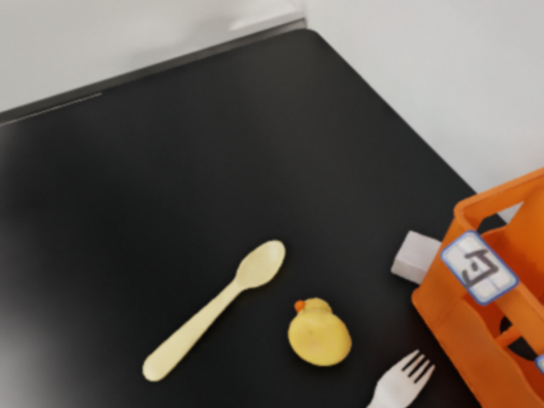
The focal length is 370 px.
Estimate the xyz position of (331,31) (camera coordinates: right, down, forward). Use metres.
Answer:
(0.086, -0.248, 0.547)

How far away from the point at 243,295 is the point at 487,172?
258mm

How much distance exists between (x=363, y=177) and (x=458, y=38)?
152 millimetres

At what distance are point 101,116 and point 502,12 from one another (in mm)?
464

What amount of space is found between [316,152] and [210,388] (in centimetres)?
26.9

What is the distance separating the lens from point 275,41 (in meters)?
0.59

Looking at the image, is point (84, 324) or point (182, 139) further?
point (182, 139)

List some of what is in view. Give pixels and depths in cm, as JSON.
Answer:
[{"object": "yellow spoon", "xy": [167, 358], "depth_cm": 30.0}, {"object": "yellow rubber duck", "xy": [315, 338], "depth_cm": 27.3}, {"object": "white fork", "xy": [398, 394], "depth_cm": 26.2}]

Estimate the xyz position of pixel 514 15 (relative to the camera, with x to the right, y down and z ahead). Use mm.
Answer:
(178, -138, 279)

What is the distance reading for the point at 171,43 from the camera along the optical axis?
0.59 metres

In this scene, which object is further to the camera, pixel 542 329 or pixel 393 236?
pixel 393 236

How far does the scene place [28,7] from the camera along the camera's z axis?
0.72 meters

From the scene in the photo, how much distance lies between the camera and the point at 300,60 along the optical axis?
54.9 centimetres

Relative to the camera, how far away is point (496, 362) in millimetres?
226

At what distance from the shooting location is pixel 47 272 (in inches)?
14.53

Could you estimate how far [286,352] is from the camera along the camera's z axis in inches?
11.80

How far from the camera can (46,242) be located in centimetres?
39.1

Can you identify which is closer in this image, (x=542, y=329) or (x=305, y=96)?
(x=542, y=329)
